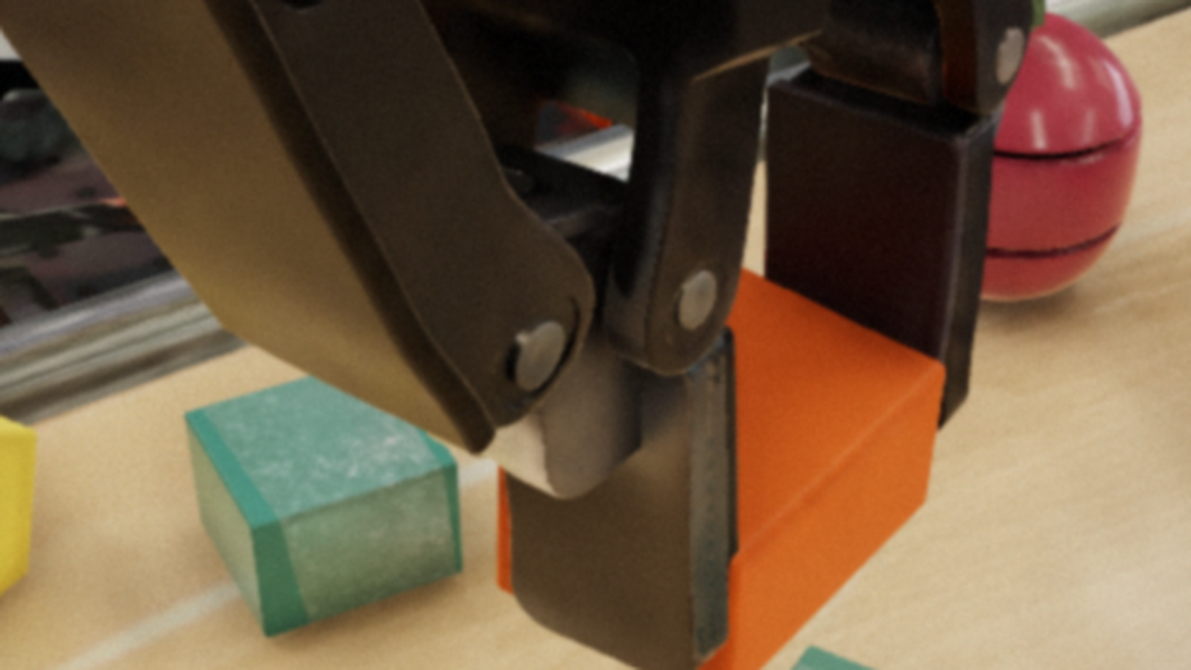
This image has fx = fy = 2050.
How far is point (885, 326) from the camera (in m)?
0.205
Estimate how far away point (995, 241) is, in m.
0.389
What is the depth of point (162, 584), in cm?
33.3
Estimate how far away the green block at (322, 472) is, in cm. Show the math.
Physical span ≈ 3.9 cm
Edge pixels: (294, 381), (364, 605)
Span in pixels = sqrt((364 - 294)^2 + (605 - 381)^2) = 235 px
Depth = focal length * physical span / span in pixels = 2050 * 3.9 / 235 = 34.0 cm
